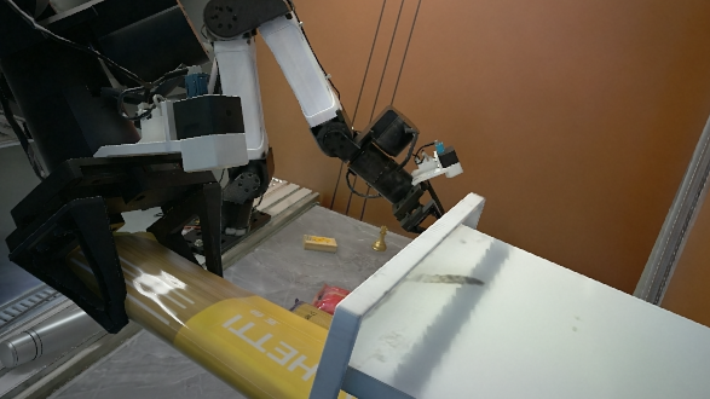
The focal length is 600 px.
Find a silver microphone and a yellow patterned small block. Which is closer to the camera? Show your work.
Silver microphone: at (51, 329), depth ≈ 64.4 cm
Yellow patterned small block: at (309, 246), depth ≈ 104.8 cm
Compare the depths: 64.4 < 104.8
Closer: silver microphone
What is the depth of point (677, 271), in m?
1.166
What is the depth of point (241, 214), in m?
1.000
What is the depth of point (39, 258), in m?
0.359
